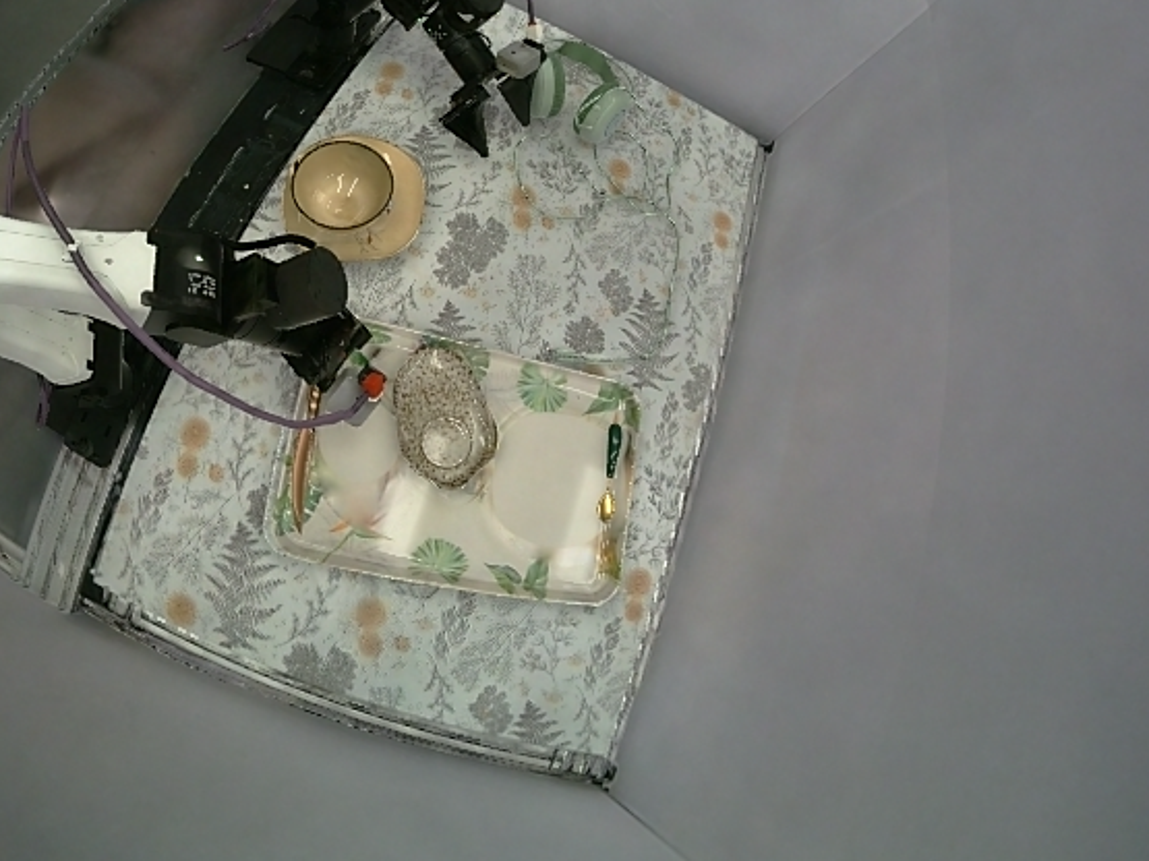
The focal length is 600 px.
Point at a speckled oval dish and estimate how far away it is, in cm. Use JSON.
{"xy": [437, 375], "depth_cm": 72.8}
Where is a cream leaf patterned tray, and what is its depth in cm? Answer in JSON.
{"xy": [479, 528], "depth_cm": 70.7}
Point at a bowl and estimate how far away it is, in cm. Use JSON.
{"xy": [336, 183], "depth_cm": 71.7}
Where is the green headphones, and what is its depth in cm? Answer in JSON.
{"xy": [601, 110], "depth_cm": 84.1}
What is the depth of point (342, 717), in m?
0.617
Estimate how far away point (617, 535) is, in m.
0.765
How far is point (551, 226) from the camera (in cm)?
86.1
